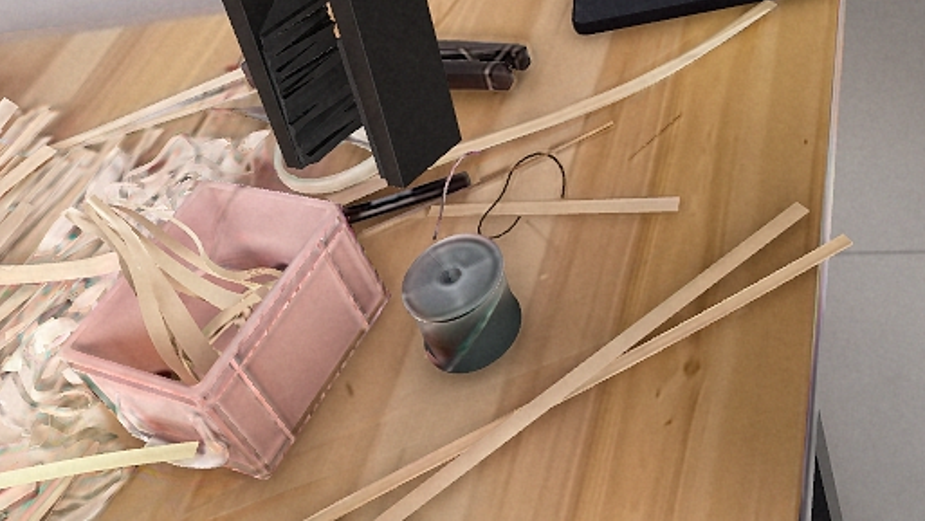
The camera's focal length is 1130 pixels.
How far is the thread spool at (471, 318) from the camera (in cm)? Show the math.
Physical size ~ 6.0 cm
Endpoints: (436, 243), (492, 363)
Size in pixels = sqrt((492 - 436)**2 + (363 - 243)**2) = 132 px
Distance = focal length * physical size / size in pixels = 1130 * 6.0 / 132 = 51.4 cm
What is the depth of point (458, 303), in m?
0.48
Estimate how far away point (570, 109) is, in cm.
62.0
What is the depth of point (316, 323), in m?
0.51
